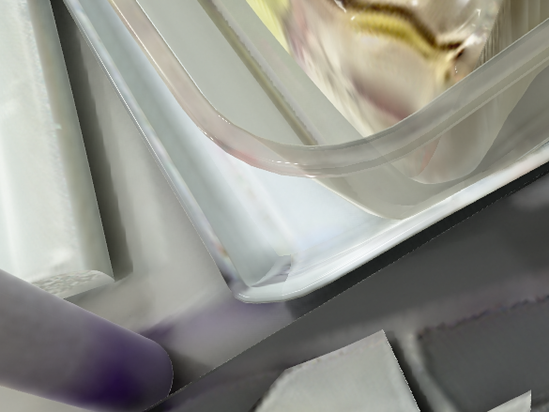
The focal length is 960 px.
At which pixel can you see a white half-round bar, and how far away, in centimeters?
(22,220), 31.3 centimeters

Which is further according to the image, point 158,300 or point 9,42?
point 9,42

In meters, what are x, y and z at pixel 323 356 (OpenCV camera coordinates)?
(0.014, 0.042, 0.267)

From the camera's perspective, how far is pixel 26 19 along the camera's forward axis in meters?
0.34

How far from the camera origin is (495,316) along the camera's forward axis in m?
0.26

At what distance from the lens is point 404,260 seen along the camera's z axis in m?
0.27

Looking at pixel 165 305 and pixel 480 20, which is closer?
pixel 480 20

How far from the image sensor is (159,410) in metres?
0.28

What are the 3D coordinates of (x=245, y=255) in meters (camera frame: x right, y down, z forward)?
(-0.009, 0.015, 0.299)

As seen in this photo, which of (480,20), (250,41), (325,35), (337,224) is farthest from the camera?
(250,41)

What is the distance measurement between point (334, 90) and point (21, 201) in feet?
0.38

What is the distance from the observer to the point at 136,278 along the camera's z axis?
0.32 metres

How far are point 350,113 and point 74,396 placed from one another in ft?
0.35

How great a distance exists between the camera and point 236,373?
0.28 m

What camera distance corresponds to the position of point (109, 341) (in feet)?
0.86

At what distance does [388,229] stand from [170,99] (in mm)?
97

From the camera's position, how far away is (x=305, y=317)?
27.5cm

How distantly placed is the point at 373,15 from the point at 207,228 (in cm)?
10.2
